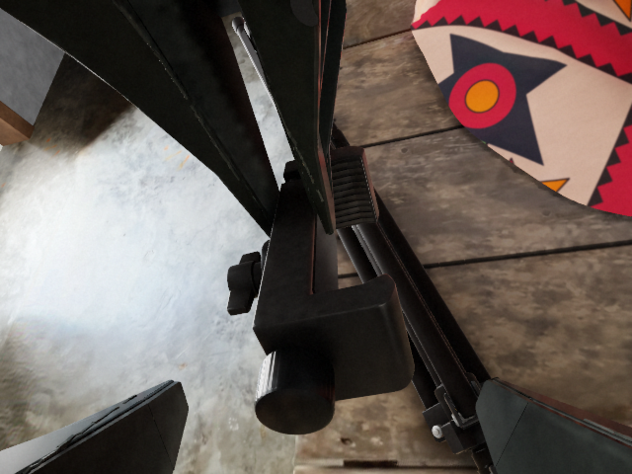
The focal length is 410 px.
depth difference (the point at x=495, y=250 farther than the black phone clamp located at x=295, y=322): 0.244 metres.
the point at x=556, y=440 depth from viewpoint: 0.070 metres.
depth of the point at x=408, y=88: 0.442 metres.
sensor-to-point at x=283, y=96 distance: 0.096 metres.
